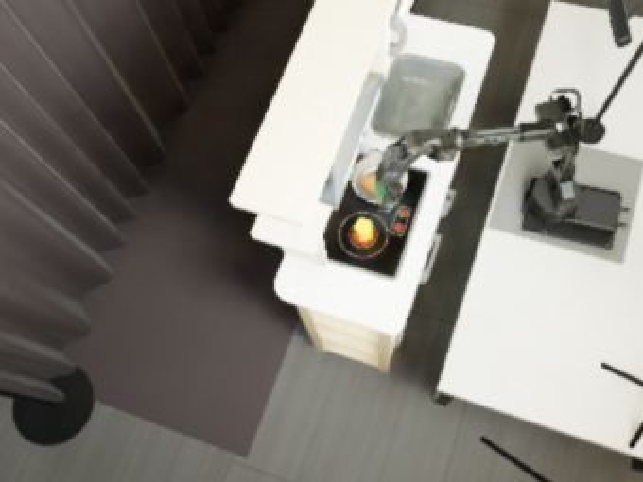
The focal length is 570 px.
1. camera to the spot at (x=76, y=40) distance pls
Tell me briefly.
Around 1.49 meters.
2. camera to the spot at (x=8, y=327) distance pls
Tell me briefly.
Around 1.53 meters.
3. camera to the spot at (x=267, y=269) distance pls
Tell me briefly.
Around 1.84 meters.
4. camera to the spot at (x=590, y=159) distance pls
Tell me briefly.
Around 1.41 meters.
